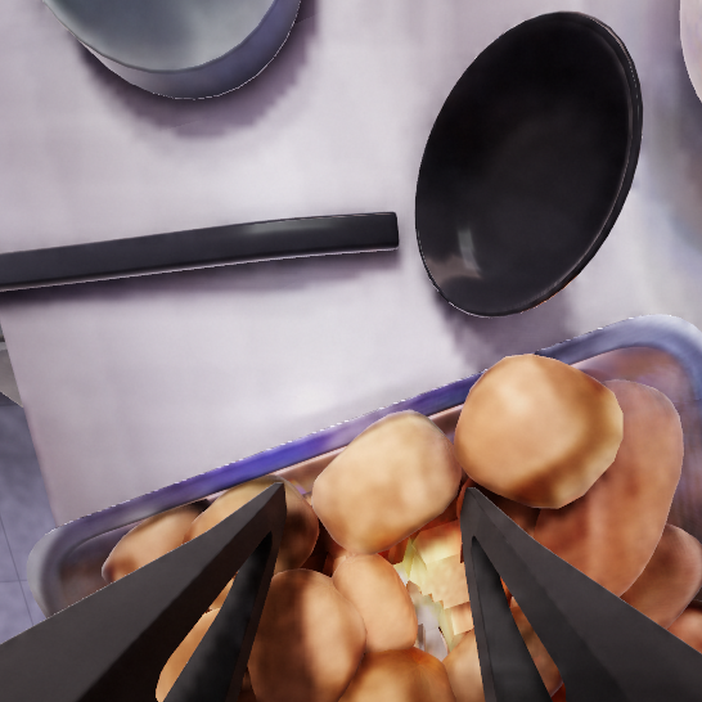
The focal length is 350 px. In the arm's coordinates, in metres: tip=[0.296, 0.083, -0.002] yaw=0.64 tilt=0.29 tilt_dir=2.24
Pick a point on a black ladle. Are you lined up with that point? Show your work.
Black ladle: at (490, 208)
Where the gripper would land: (376, 474)
Gap right in the picture ~ 0.036 m
Gap up in the picture ~ 0.102 m
Picture right, in the arm's axes = (cos(yaw), sin(yaw)) = (cos(0.64), sin(0.64)) = (0.802, 0.597)
Picture up, in the arm's axes = (-sin(yaw), cos(yaw)) = (-0.597, 0.802)
Move = gap right * picture right + gap up * picture up = 0.036 * (0.802, 0.597) + 0.102 * (-0.597, 0.802) = (-0.032, 0.103) m
Goal = tip + move = (0.296, 0.083) + (-0.032, 0.103) = (0.264, 0.186) m
Distance to move = sqrt((-0.032)**2 + 0.103**2) = 0.108 m
Lined up (within 0.02 m)? 0.108 >= 0.02, so no
